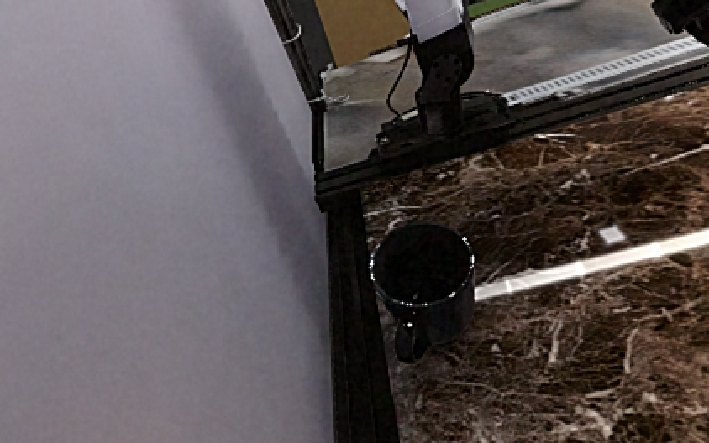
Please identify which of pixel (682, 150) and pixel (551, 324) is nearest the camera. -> Pixel (551, 324)
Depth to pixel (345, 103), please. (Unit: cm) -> 71.0 centimeters
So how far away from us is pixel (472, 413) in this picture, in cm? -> 25.3 centimeters
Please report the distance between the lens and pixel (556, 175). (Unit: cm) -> 39.7 centimeters
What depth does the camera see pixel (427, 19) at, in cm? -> 36.6 centimeters
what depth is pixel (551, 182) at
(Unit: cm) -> 39.2 centimeters
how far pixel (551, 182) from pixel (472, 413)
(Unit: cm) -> 29.2 centimeters
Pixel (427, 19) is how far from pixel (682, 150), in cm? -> 33.7 centimeters
